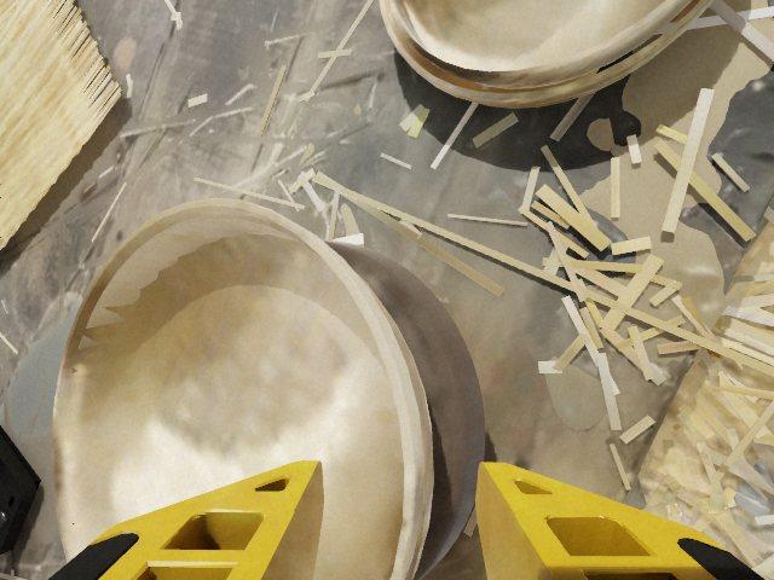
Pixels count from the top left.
### Give the end-effector-frame move to the surface at <429, 17>, all three parts. No need to be exact.
Right: 2 cm, up: 12 cm and forward: 21 cm

### Is the surface at <380, 498> on the gripper's line, within 2.3 cm?
No

### Sideways, where's the surface at <698, 485> compared to the fingertips? No need to be exact.
Right: 16 cm

### Give the along-axis distance from the fingertip plane to the surface at <698, 485>. No need to be exact.
11 cm

### Give the along-axis distance from the fingertip plane to the surface at <380, 498>. No need to be exact.
3 cm

